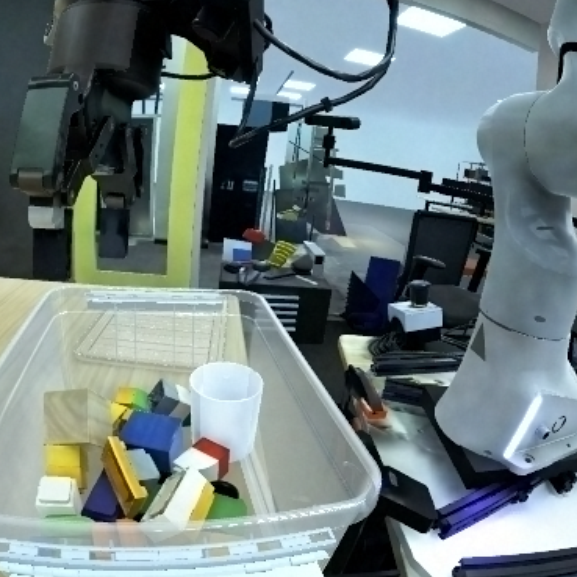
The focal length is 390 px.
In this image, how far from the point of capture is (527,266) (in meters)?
0.322

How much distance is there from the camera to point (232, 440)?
0.363 m

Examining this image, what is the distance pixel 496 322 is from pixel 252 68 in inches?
12.61

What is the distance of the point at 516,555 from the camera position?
0.833 ft

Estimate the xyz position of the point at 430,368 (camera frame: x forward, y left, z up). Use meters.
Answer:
(0.619, -0.237, -0.133)

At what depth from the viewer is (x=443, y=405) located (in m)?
0.426

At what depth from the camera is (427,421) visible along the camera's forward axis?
1.612 feet

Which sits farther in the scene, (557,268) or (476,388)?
(476,388)

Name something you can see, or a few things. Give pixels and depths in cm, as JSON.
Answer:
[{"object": "white cup", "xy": [227, 404], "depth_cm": 34.5}, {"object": "white brick", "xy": [47, 499], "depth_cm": 23.5}, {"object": "wooden toy block", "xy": [85, 418], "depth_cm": 29.8}, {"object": "clear plastic box", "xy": [163, 569], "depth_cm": 13.3}, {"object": "yellow bricks", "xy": [58, 466], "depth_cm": 27.7}]

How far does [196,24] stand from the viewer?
0.557 ft

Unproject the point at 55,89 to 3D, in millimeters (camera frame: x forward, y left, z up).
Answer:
(145, 108, 92)

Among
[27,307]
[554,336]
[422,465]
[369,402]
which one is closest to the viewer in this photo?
[554,336]

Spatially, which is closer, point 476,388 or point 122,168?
point 122,168

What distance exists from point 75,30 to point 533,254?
0.396 m

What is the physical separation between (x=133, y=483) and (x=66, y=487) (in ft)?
0.189

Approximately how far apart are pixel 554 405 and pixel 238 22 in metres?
0.443

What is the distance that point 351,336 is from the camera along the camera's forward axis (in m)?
0.754

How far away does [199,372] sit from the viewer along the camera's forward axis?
15.51 inches
